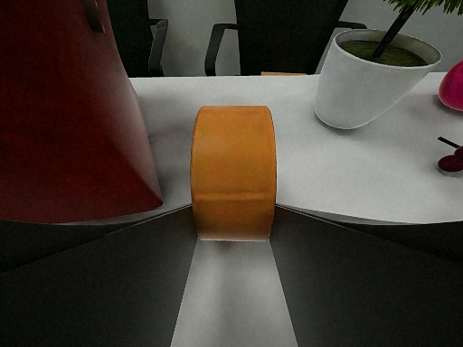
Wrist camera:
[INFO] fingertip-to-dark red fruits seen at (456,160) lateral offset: 23.2 centimeters right
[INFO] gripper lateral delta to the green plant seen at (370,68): 12.6 centimeters right
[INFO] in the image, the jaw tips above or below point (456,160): below
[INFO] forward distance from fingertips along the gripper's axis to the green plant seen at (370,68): 10.6 centimeters
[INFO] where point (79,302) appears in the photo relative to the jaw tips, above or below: below
